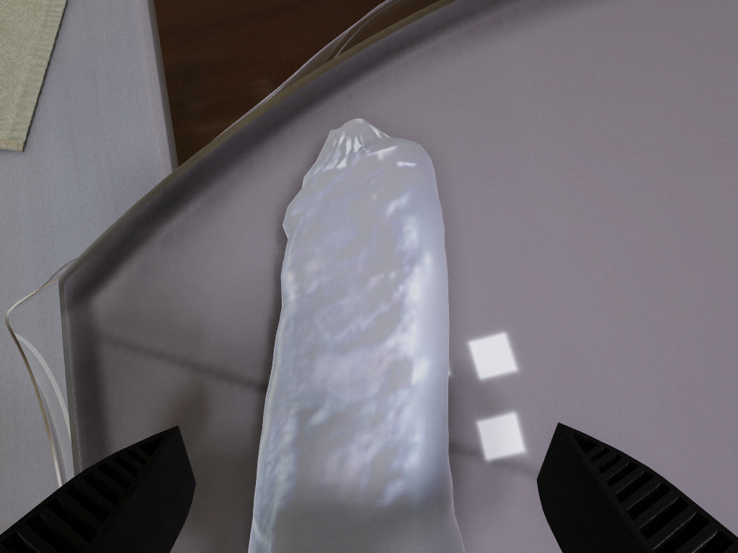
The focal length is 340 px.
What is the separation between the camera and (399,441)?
119mm

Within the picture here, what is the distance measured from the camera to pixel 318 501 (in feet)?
0.369

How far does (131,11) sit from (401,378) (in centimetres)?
40.0

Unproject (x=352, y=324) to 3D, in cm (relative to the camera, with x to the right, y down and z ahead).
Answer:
(-0.6, 1.8, 12.4)

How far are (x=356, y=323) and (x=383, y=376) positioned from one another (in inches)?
0.86

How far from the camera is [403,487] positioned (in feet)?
0.380

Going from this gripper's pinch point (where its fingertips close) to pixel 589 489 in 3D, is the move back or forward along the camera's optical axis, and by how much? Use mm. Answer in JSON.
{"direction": "back", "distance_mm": 39}

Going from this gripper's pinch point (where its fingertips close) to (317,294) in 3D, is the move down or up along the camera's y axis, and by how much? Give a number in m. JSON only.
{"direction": "up", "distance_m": 0.031}

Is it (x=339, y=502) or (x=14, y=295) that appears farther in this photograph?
(x=14, y=295)

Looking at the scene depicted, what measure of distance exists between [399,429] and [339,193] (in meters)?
0.090

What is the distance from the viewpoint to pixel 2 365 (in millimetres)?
251

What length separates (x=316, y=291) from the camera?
0.414 feet

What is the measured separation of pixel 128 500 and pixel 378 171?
11.8cm

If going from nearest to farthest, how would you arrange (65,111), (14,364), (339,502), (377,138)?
1. (339,502)
2. (377,138)
3. (14,364)
4. (65,111)

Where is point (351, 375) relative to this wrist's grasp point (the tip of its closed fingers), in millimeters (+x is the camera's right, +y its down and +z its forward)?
(-6, -2, 11)

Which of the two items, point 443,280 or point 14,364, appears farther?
point 14,364

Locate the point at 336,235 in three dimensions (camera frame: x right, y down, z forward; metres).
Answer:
(-0.012, -0.015, 0.128)

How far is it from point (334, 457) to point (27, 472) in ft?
0.897

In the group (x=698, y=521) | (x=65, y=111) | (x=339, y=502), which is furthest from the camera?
(x=65, y=111)

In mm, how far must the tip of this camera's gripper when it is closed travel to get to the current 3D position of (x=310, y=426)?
26

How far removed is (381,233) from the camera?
12.6cm

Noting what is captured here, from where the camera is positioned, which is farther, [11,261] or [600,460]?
[11,261]

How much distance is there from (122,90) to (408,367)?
34.2 centimetres

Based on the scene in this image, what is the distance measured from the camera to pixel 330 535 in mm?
111

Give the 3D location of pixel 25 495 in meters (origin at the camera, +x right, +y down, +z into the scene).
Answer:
(-0.242, 0.154, 0.237)

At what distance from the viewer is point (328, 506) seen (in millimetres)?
113

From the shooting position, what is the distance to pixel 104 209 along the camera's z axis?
272 millimetres
